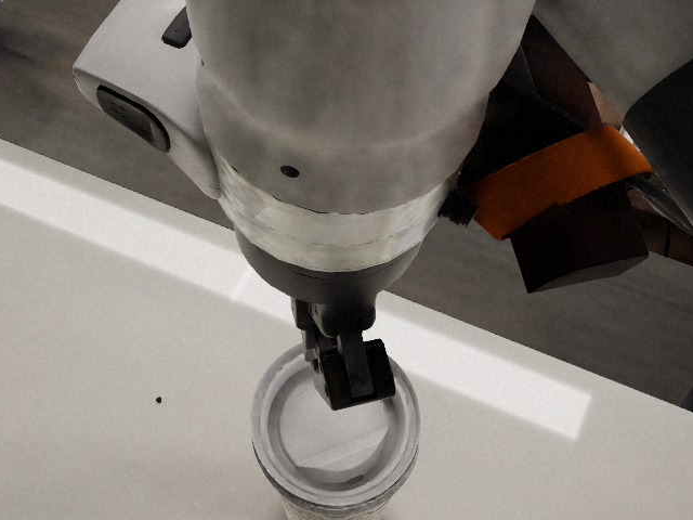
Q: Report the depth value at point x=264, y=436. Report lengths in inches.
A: The camera is separated from point x=264, y=436 by 21.2 inches.
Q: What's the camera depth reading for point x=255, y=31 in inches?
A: The camera sees point x=255, y=31 at a depth of 8.6 inches.
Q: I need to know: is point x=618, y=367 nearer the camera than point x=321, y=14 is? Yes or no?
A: no
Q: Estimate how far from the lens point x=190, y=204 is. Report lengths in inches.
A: The range from the camera to point x=190, y=204 is 72.2 inches.
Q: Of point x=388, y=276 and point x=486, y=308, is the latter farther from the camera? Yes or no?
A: yes
